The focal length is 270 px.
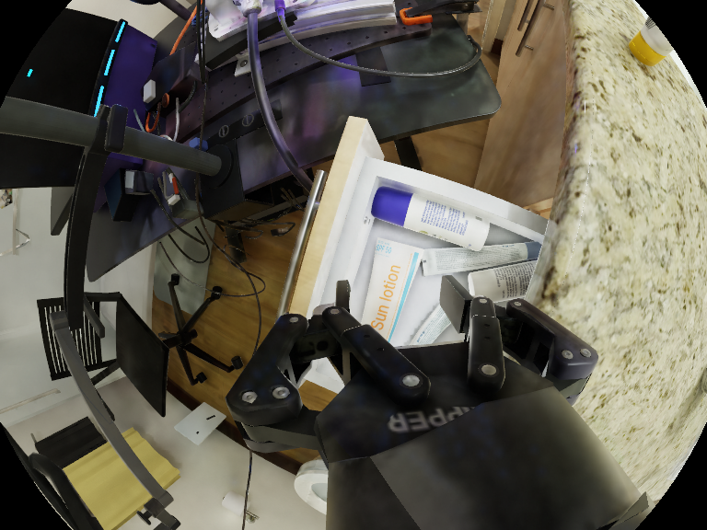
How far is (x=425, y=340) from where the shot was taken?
27.9 cm

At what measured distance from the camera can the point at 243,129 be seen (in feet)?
1.050

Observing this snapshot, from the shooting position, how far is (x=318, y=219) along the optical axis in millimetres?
227

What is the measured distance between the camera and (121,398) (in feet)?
3.404

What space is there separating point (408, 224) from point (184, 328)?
1.329 metres

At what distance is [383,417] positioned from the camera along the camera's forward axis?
0.066 m

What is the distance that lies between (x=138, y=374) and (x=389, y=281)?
1.267 m

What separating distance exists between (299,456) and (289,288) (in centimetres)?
142.6

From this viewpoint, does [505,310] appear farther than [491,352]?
Yes

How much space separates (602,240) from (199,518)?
151.5 centimetres

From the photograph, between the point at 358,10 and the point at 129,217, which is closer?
the point at 358,10

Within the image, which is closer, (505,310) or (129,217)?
(505,310)

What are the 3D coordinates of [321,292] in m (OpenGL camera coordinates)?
(-0.031, -0.027, -0.260)

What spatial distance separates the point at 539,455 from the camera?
27 mm

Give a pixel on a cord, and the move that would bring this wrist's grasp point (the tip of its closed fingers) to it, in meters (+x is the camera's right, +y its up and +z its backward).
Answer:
(321, 57), offset (-0.061, 0.238, -0.052)

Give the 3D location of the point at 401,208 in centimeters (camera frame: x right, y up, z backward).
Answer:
(4.7, 5.6, -25.5)

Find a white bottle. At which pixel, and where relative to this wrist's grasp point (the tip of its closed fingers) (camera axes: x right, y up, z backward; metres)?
[450, 228], offset (0.067, 0.050, -0.074)

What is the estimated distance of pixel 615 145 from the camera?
0.121 meters

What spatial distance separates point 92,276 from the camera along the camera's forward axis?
48.8 centimetres

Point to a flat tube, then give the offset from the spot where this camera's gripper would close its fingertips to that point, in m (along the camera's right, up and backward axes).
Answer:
(463, 258), offset (0.090, 0.022, -0.096)

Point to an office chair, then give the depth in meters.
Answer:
[136, 340], 0.832 meters
